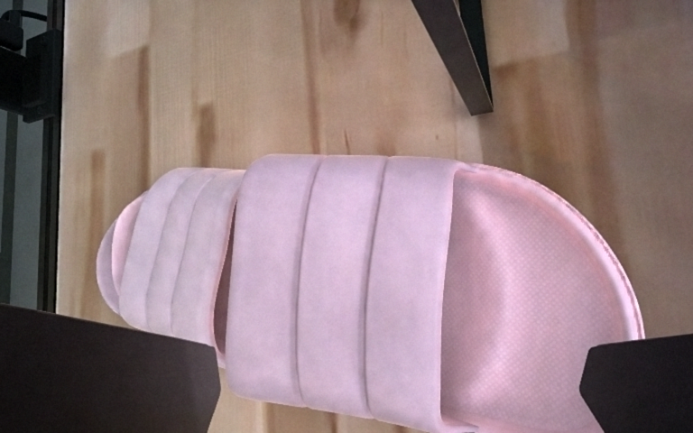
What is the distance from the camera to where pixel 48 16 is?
38.0cm

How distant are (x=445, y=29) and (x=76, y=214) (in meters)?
0.308

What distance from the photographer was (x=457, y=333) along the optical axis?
0.170 metres

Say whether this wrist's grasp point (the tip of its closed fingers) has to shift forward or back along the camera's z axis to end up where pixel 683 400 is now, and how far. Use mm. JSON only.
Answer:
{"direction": "back", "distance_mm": 27}

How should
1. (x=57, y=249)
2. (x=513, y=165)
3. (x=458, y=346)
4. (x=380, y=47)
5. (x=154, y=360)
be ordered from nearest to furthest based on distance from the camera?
(x=154, y=360)
(x=458, y=346)
(x=513, y=165)
(x=380, y=47)
(x=57, y=249)

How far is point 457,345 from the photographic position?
0.554 ft

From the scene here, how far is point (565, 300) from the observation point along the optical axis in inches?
5.68

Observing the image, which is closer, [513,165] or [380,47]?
[513,165]

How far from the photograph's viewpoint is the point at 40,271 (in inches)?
13.71

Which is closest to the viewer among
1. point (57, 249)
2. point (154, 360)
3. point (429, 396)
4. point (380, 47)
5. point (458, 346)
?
point (154, 360)

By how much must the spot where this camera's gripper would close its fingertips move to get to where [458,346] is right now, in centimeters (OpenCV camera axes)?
(3.0, 1.8, 7.6)

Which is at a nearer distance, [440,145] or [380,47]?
[440,145]

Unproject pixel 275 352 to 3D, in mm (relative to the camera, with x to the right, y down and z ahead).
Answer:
(-23, 45, 150)

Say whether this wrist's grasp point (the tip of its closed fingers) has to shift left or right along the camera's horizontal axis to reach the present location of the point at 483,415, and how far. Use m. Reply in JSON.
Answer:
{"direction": "right", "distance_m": 0.035}

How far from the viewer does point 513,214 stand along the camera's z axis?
161 millimetres

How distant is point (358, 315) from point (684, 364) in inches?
3.65

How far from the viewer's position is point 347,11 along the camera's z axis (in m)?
0.264

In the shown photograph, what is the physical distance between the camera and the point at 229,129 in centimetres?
28.9

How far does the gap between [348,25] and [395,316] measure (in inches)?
7.31

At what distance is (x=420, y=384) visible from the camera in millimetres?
137

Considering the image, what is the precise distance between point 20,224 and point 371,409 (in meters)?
1.955

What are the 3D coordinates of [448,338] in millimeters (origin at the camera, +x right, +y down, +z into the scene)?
(38, 46, 172)

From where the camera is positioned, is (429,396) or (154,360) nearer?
(154,360)

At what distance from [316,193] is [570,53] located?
0.474ft

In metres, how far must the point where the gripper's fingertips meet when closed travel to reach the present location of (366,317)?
0.053

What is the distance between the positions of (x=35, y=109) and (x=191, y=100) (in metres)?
0.155

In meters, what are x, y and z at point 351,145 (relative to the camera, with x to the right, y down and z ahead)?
(0.003, -0.039, 0.253)
